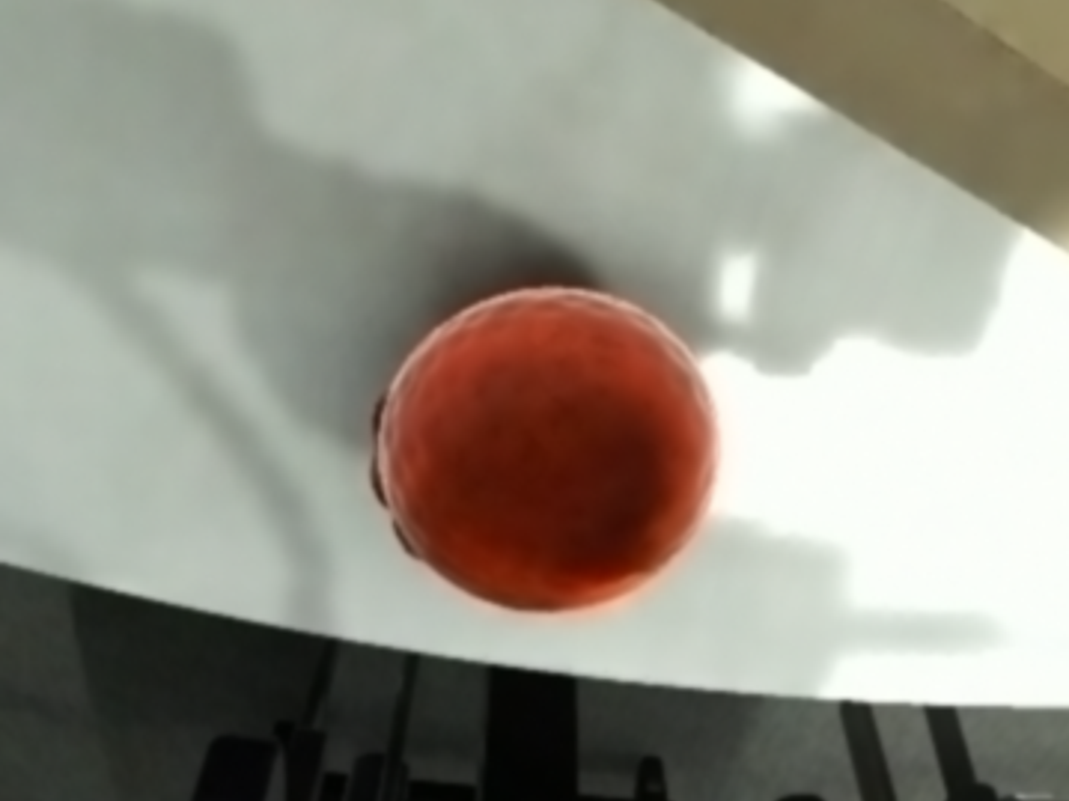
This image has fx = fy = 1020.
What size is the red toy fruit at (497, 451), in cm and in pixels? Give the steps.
Physical size ≈ 4.2 cm
Endpoints: (375, 451), (720, 451)
Size in the image = 720 - 375 = 345 px
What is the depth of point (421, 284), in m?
0.140
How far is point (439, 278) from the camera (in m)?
0.139
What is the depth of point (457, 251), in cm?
13.7
